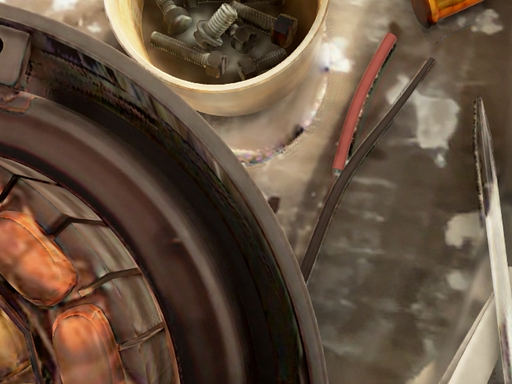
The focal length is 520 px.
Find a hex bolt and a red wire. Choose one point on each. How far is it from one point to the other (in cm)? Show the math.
Hex bolt: pixel (286, 35), depth ≈ 15.4 cm
Red wire: pixel (389, 39), depth ≈ 16.2 cm
Offset in the image plane ≈ 3.2 cm
Depth offset = 16.2 − 15.4 = 0.8 cm
Total distance = √(offset in the image plane² + depth offset²) = √(3.2² + 0.8²) = 3.3 cm
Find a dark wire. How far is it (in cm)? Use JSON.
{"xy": [313, 251], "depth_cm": 15.9}
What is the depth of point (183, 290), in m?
0.124
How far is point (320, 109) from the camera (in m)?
0.166
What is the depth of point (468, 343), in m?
0.155
